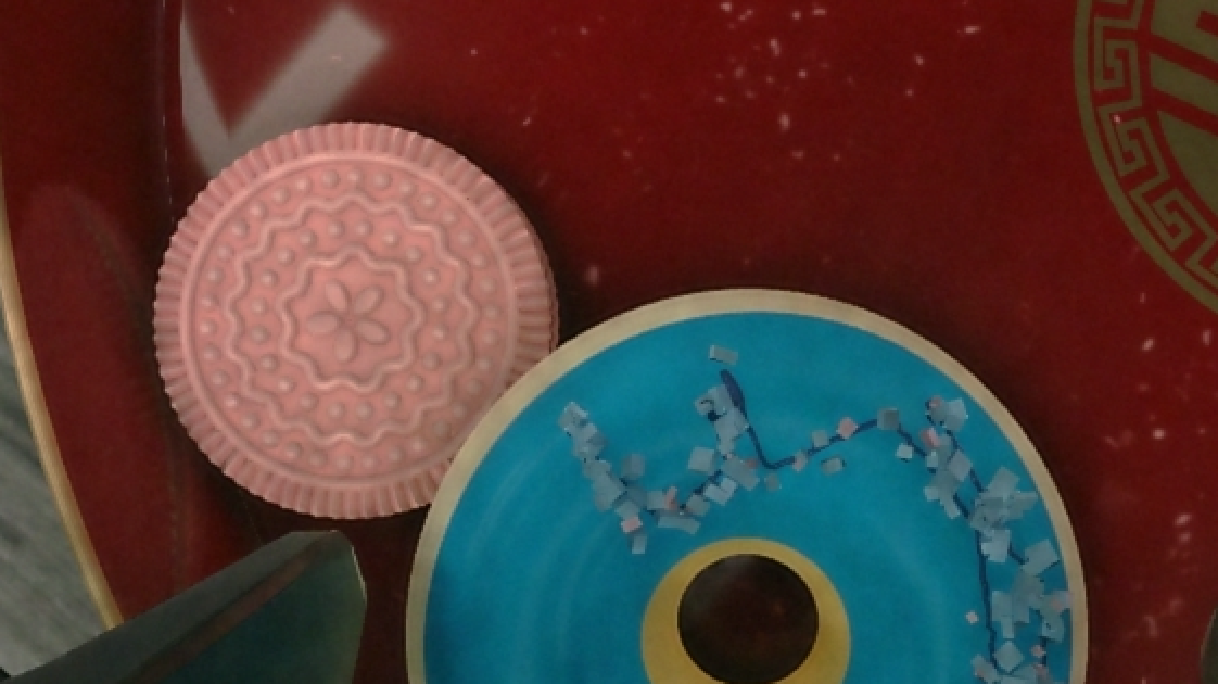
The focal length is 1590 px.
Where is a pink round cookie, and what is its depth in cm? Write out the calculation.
Position in the image: (361, 261)
Edges: (219, 466), (468, 159)
Size in pixels = sqrt((468 - 219)^2 + (466 - 159)^2) = 395 px
Physical size: about 4.3 cm
Distance from the camera = focal length * physical size / size in pixels = 1590 * 4.3 / 395 = 17.3 cm
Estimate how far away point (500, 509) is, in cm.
15.0
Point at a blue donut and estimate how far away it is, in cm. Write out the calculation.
Position in the image: (904, 682)
Edges: (410, 584), (1083, 584)
Size in pixels = 1083 - 410 = 673 px
Physical size: about 6.5 cm
Distance from the camera = focal length * physical size / size in pixels = 1590 * 6.5 / 673 = 15.4 cm
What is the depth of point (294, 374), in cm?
17.4
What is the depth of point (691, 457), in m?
0.149
